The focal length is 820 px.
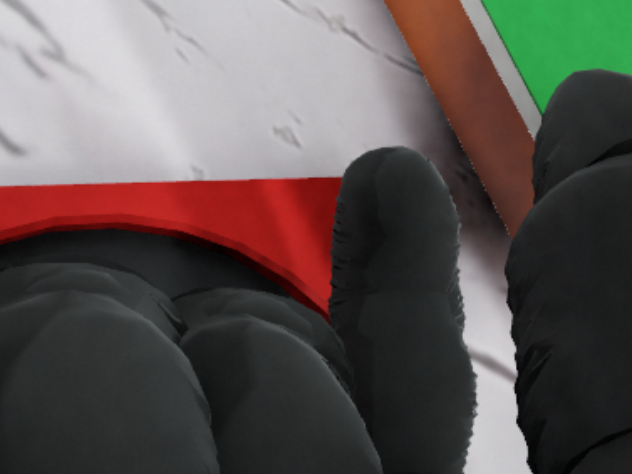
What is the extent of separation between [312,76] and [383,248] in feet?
0.28

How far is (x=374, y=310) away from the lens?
13.1cm

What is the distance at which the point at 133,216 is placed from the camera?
14.3 centimetres

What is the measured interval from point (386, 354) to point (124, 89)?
8.3 centimetres

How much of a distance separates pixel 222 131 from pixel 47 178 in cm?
4.3

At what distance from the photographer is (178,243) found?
15.2 centimetres

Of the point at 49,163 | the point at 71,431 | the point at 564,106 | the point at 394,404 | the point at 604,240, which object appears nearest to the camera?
the point at 71,431

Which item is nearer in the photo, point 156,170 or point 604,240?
point 604,240

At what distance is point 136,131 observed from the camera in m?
0.17

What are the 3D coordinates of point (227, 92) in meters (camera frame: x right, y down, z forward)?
(-0.020, -0.033, 0.187)

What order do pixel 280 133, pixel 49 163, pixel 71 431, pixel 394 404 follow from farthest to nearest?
1. pixel 280 133
2. pixel 49 163
3. pixel 394 404
4. pixel 71 431

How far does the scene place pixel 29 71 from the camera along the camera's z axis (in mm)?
159

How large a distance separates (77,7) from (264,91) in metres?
0.05

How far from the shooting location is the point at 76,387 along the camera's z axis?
1.83 inches

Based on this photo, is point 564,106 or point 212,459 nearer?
point 212,459

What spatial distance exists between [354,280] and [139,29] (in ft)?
0.27

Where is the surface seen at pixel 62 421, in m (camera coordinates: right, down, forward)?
(-0.014, 0.010, 0.044)

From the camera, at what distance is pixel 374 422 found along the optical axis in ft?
0.41

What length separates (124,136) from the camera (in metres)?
0.17

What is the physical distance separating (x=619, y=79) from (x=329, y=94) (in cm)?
11.2

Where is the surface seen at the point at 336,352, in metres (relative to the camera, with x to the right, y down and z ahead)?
(0.002, 0.011, 0.076)

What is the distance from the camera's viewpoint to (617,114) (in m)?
0.09

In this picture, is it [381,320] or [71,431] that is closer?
[71,431]
